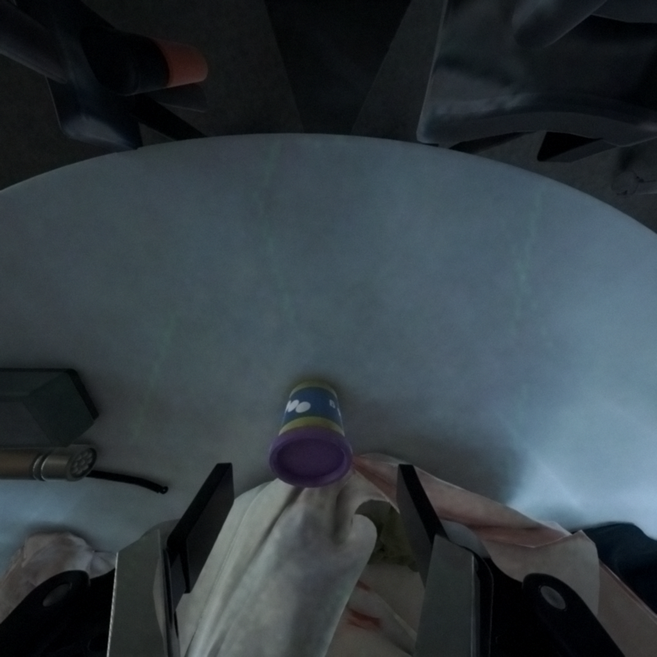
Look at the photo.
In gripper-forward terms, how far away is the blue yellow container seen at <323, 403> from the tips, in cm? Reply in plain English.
Counting only the direction the gripper points, the blue yellow container seen at <323, 403> is ahead of the jaw tips by 3.6 cm.
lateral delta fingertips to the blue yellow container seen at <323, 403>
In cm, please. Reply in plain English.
The lateral shift required before the jaws line up with the blue yellow container seen at <323, 403> is 0.4 cm to the right.
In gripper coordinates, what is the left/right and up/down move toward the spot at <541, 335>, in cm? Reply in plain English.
The in-plane displacement from the gripper axis to the spot at <541, 335> amounts to 15.8 cm to the right and 6.0 cm up.
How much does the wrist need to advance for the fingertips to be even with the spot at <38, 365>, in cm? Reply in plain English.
Only counting the approach direction, the spot at <38, 365> is forward of the fingertip plane by 5.2 cm.
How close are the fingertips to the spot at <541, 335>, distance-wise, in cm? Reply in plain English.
Distance from the claw tips to the spot at <541, 335> is estimated at 17.6 cm.
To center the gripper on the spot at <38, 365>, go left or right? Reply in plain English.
Horizontally, the spot at <38, 365> is offset from the gripper to the left.
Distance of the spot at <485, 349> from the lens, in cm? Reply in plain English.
In this image, the depth of the spot at <485, 349> is roughly 16.9 cm.
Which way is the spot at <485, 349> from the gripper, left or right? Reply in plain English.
To bring the tool in line with the spot at <485, 349>, nudge it right.
